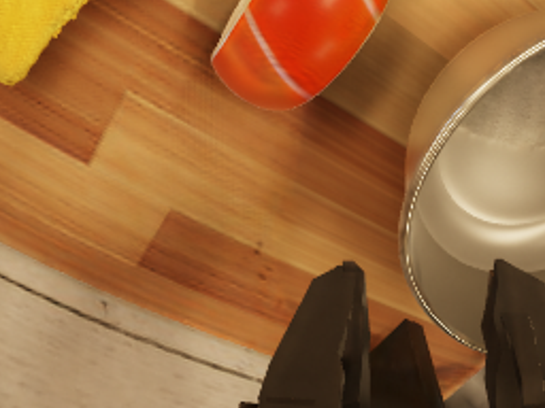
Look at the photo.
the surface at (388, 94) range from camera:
16.3cm
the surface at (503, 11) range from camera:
14.7cm
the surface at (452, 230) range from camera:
18.9cm
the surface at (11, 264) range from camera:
18.8cm
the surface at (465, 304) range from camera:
17.0cm
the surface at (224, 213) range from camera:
18.7cm
